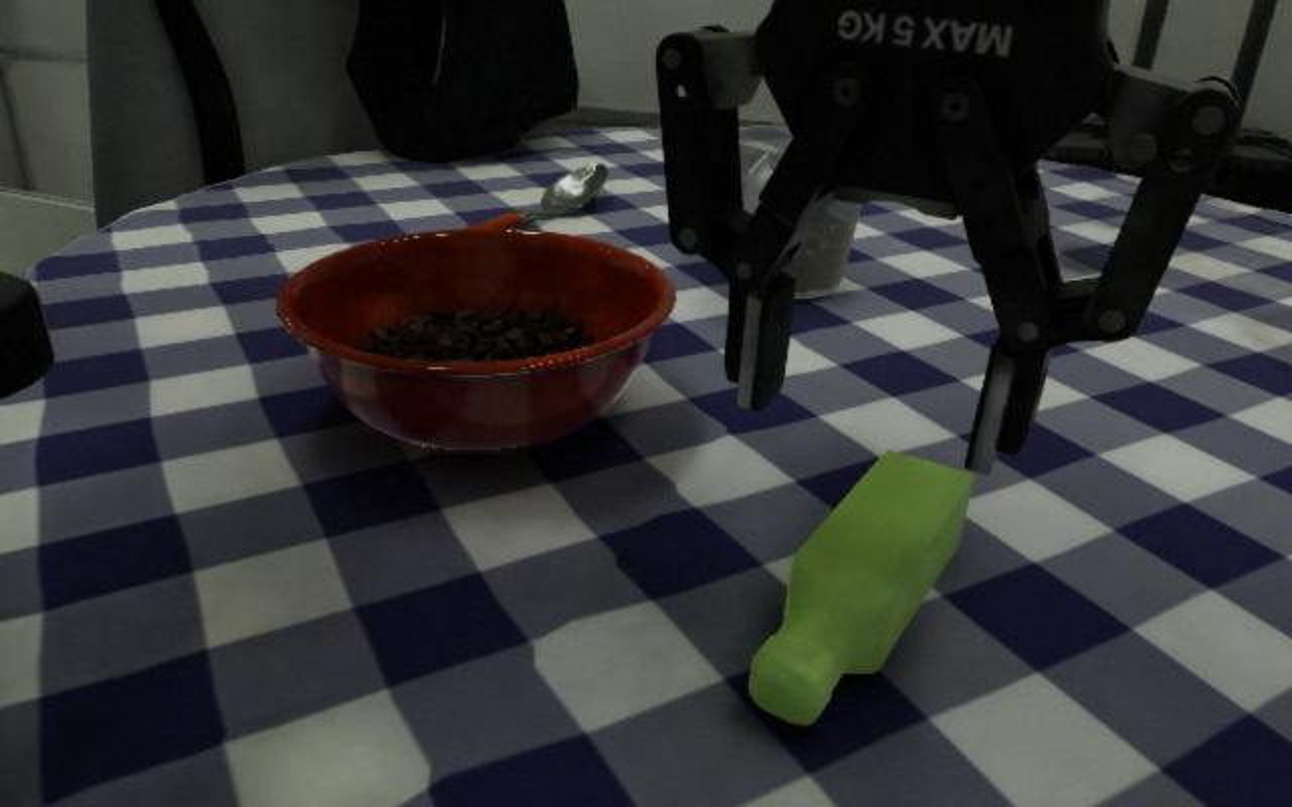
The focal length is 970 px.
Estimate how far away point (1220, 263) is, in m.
0.65
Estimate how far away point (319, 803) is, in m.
0.24
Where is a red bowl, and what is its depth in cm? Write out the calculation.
Position in the image: (584, 388)
Opposite edges: (298, 340), (649, 340)
Span in pixels = 649 − 298 = 351 px
True span ≈ 12.9 cm
Distance from the camera = focal length × true span / span in pixels = 970 × 12.9 / 351 = 35.6 cm
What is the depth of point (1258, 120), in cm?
163.2
